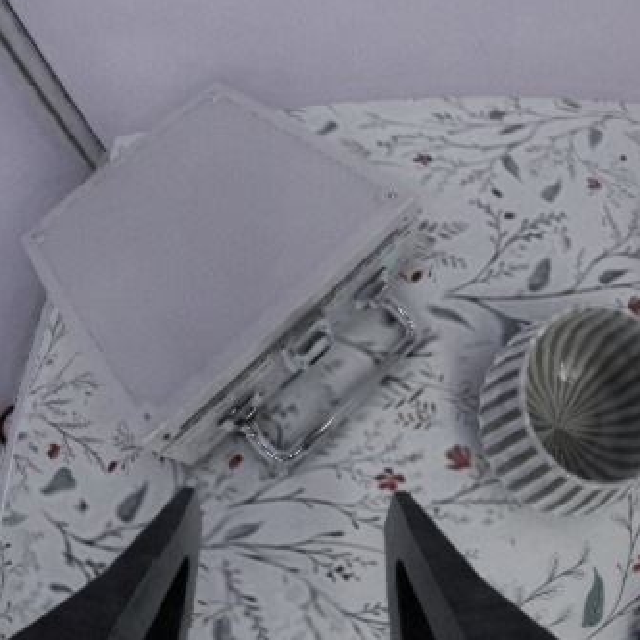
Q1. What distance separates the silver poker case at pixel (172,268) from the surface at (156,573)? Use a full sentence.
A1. Between the silver poker case at pixel (172,268) and the surface at (156,573), the distance is 20.6 cm.

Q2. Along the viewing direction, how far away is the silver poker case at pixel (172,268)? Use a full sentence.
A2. The z-distance from the camera to the silver poker case at pixel (172,268) is 24.6 cm.

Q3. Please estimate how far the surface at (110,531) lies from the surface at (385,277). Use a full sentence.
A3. The real-world distance between the surface at (110,531) and the surface at (385,277) is approximately 23.3 cm.

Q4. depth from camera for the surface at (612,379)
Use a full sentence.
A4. The range from the camera to the surface at (612,379) is 22.9 cm.

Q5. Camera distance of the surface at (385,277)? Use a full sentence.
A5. The surface at (385,277) lies at roughly 26.8 cm from the camera.

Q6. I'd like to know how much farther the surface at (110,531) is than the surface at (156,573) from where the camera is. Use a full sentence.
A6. The depth of the surface at (110,531) minus the depth of the surface at (156,573) comes out to 18.4 cm.

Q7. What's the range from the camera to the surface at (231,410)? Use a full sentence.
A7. From the viewpoint of this photo, the surface at (231,410) is 24.0 cm away.

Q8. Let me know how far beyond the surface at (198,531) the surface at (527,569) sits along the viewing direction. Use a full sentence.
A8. The depth of the surface at (527,569) minus the depth of the surface at (198,531) comes out to 11.6 cm.

